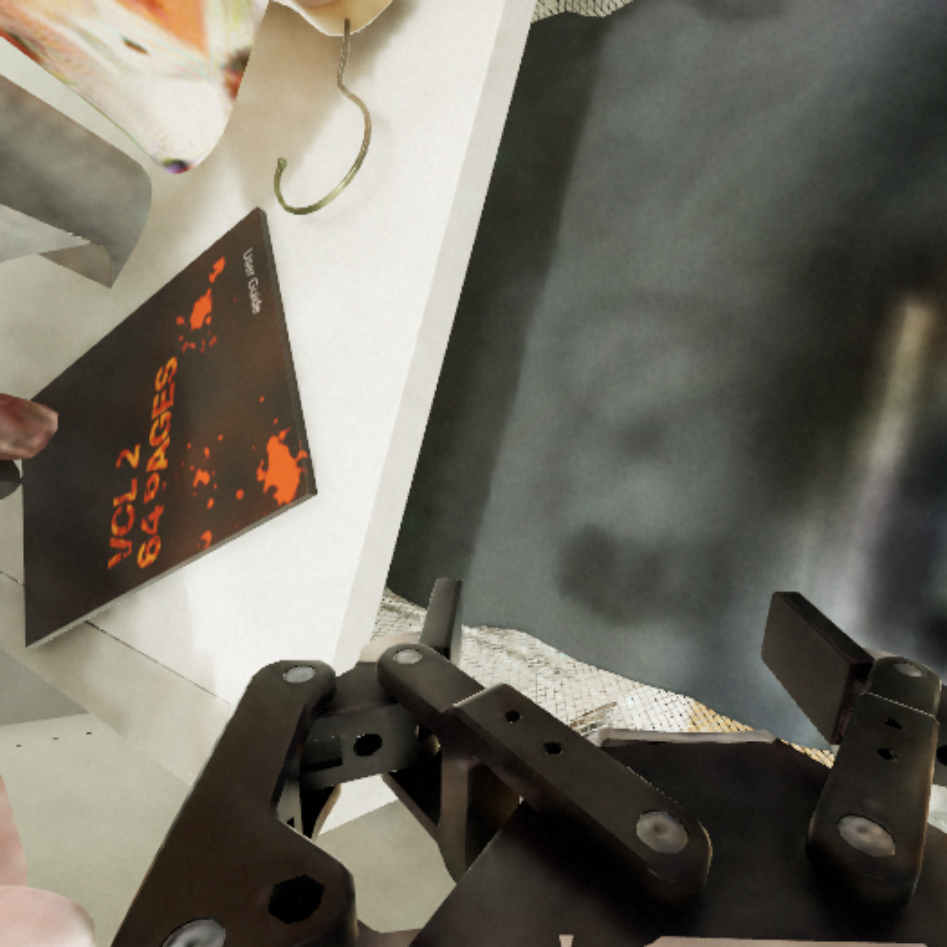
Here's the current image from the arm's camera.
(1) You're looking through the wrist camera. How would you move to aim straight at the wooden hanger (inches)? Return JSON. Positive means right and up.
Solution: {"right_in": -3.8, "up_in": 8.0}
(2) How far is the surface at (850, 49) from the end effector fingertips (inches)? Return JSON.
Solution: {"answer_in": 11.5}
(3) Where's the surface at (390, 340) relative to the claw, left or right? Return JSON.
Solution: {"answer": "left"}
(4) Along the gripper's forward direction, how far do the fingertips have left to the wooden hanger (inches)? Return JSON.
Solution: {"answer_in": 5.4}
